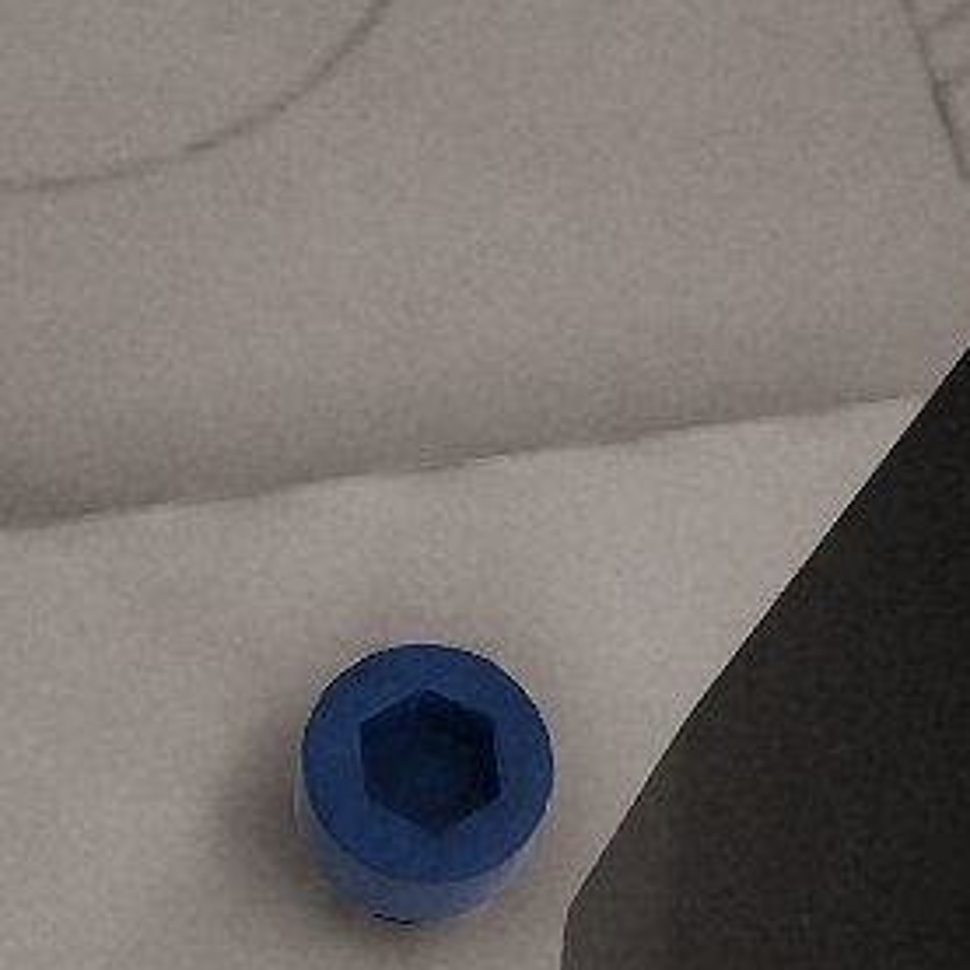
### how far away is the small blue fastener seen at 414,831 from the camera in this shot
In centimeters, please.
12.2 cm.

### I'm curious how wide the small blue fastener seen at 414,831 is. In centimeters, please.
1.3 cm.

